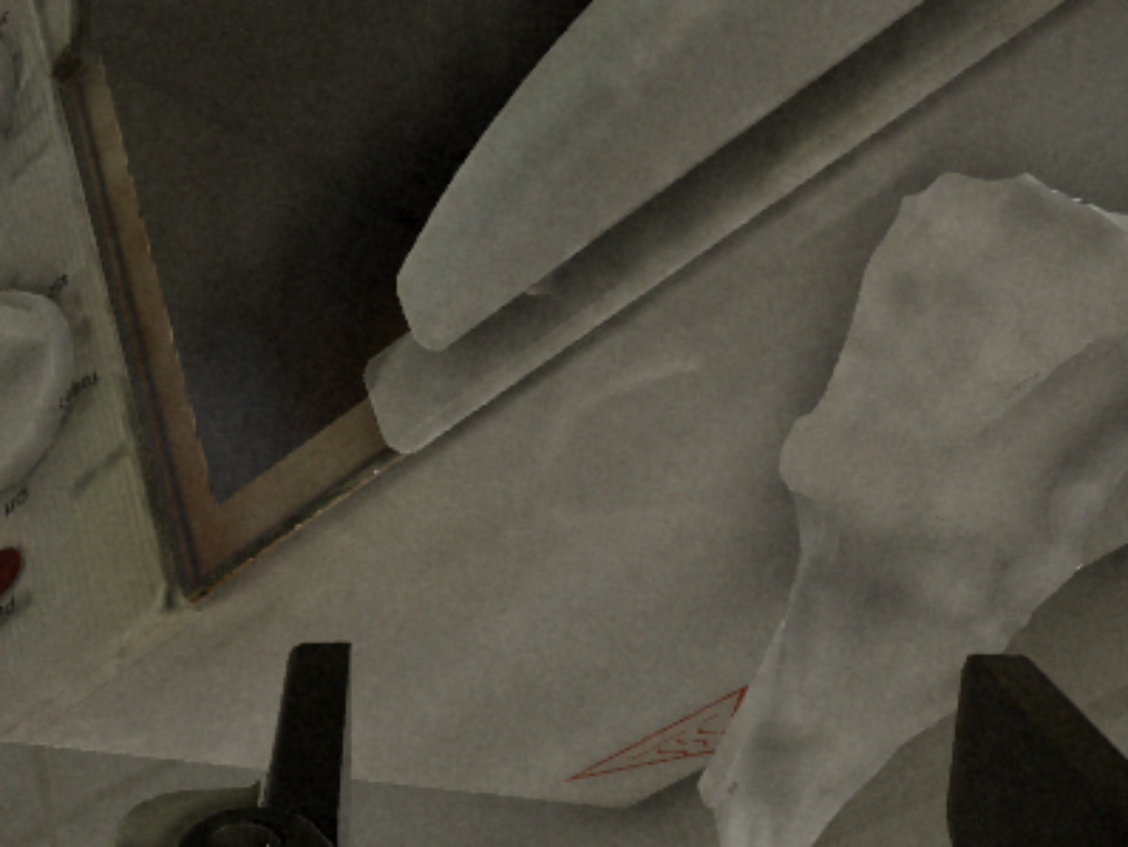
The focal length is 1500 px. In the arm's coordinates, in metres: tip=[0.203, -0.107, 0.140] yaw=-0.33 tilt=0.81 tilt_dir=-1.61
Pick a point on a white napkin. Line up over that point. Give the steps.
White napkin: pixel (990, 324)
Where the gripper would land: (473, 271)
Error right in the image ≈ 0.073 m
Error up in the image ≈ -0.015 m
Image right, in the arm's axes = (cos(yaw), sin(yaw)) = (cos(-0.33), sin(-0.33)) = (0.946, -0.324)
Image up, in the arm's axes = (-sin(yaw), cos(yaw)) = (0.324, 0.946)
Move = error right × image right + error up × image up = 0.073 × (0.946, -0.324) + (-0.015) × (0.324, 0.946) = (0.064, -0.038) m
Goal = tip + move = (0.203, -0.107) + (0.064, -0.038) = (0.267, -0.145) m
Length of the move = √(0.064² + (-0.038)²) = 0.074 m
Lined up already (within 0.02 m)? 0.074 ≥ 0.02, so no
